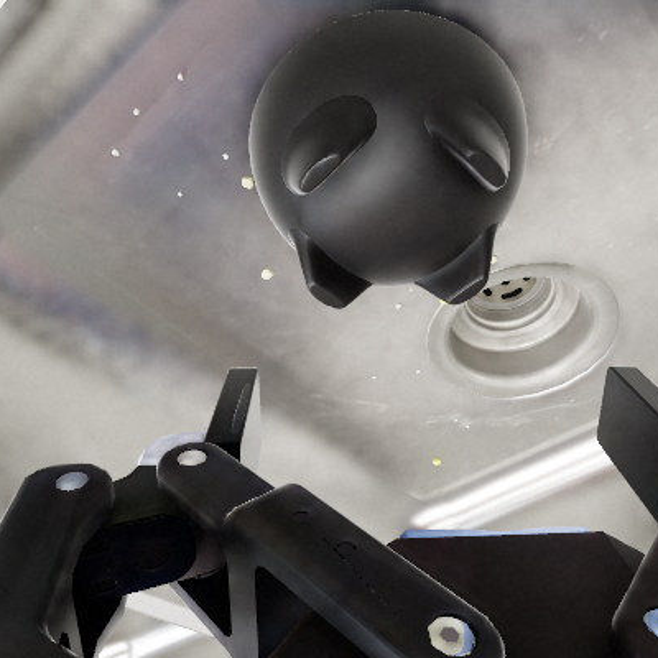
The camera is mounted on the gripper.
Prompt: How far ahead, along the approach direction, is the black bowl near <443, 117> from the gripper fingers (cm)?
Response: 8.6cm

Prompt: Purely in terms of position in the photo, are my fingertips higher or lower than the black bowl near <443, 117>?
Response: lower

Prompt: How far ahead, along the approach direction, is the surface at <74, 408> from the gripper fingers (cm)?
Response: 15.1cm

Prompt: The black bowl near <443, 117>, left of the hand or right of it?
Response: right

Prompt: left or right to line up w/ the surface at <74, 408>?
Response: left

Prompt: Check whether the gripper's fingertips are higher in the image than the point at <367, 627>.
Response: yes

